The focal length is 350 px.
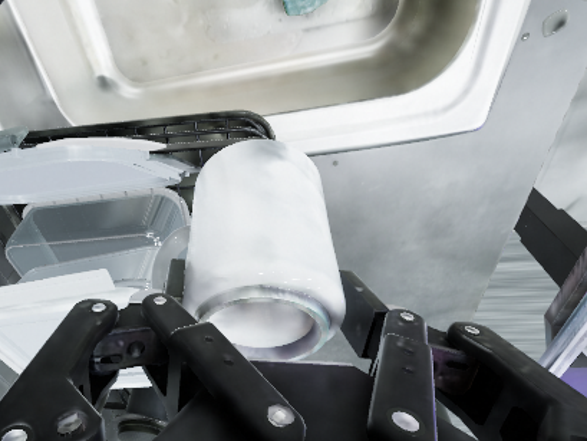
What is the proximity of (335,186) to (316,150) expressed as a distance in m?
0.049

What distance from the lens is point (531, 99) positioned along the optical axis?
14.71 inches

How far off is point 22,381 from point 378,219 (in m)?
0.399

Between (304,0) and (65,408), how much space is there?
42.2 centimetres

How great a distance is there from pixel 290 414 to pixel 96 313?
0.063m

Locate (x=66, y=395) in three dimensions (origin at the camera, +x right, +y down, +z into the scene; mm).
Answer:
(-48, 37, 61)

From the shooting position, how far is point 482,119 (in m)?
0.374

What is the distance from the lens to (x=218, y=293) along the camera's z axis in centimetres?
12.9

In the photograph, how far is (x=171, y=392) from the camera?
0.296 ft

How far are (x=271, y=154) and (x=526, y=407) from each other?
0.132 meters

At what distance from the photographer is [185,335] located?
0.084 m

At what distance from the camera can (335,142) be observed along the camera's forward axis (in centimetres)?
36.9

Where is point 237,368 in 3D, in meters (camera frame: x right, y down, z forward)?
(-0.014, 0.035, 0.077)

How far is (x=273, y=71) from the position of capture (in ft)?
1.465

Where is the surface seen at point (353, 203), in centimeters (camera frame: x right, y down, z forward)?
(5.3, -1.5, 41.7)

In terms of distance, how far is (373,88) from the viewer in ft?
1.252

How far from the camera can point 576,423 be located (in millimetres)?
94

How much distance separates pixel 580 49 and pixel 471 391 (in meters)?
0.325
